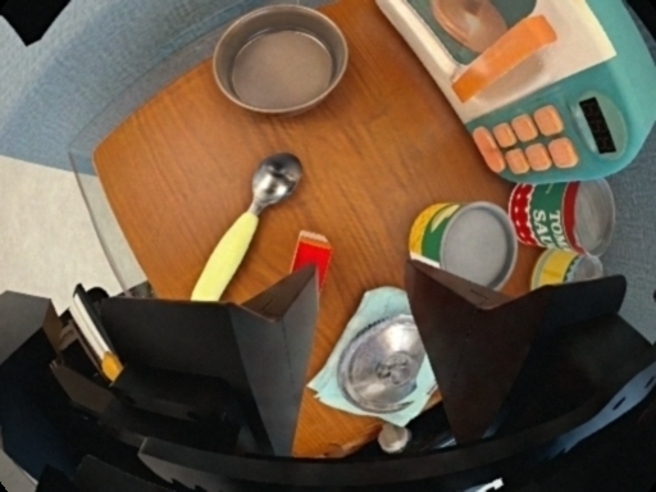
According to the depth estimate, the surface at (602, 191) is 14.5 cm from the camera.
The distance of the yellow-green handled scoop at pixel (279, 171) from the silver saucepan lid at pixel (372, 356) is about 15.7 cm.
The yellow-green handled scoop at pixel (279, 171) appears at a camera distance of 18.5 cm.
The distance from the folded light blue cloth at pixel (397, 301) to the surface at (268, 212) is 12.2 cm.
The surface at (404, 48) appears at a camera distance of 19.2 cm.
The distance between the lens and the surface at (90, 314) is 20.1 cm.
